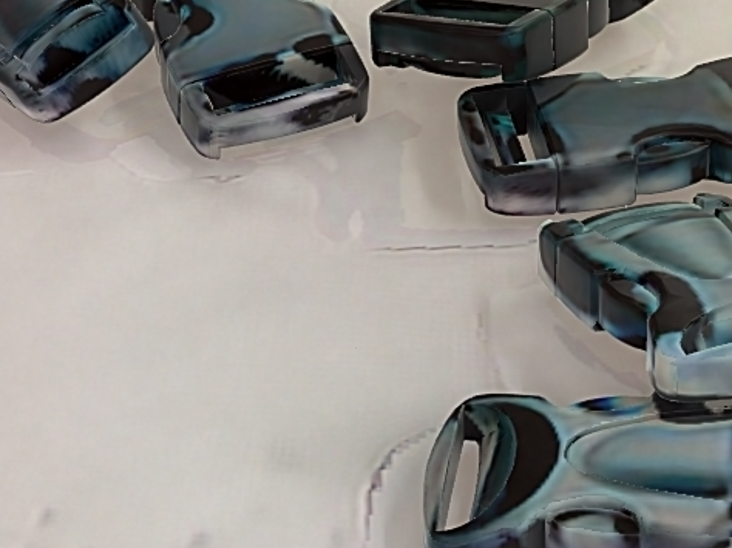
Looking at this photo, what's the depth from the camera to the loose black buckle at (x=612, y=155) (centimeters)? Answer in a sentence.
I'd say 31.8 cm.

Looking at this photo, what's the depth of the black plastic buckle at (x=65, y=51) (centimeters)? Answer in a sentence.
I'd say 34.1 cm.

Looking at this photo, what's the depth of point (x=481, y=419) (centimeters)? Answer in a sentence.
I'd say 28.2 cm.

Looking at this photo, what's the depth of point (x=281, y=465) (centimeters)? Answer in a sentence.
I'd say 28.7 cm.

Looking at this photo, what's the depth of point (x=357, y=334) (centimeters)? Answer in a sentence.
I'd say 30.7 cm.

